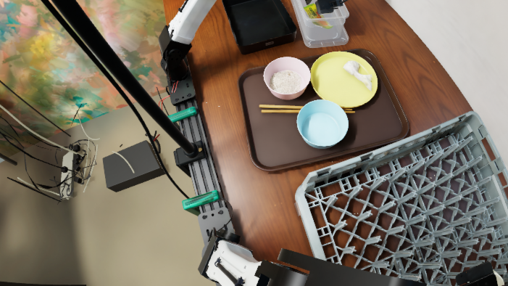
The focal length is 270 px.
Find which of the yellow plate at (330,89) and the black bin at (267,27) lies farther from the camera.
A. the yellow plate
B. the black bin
B
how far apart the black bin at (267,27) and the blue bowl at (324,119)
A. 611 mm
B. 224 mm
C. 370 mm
C
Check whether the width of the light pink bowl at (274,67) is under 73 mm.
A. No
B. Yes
A
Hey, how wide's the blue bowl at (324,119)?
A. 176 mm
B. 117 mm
B
